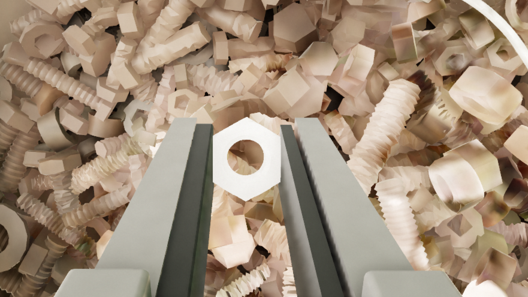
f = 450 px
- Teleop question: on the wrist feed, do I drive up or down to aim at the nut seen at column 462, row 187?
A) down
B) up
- A) down
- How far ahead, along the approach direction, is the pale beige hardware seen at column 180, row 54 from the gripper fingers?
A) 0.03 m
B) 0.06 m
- B) 0.06 m
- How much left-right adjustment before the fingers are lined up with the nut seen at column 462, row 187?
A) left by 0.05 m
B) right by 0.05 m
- B) right by 0.05 m
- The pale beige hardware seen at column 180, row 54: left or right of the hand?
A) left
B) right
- A) left
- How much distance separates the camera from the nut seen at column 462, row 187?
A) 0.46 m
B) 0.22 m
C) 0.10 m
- C) 0.10 m
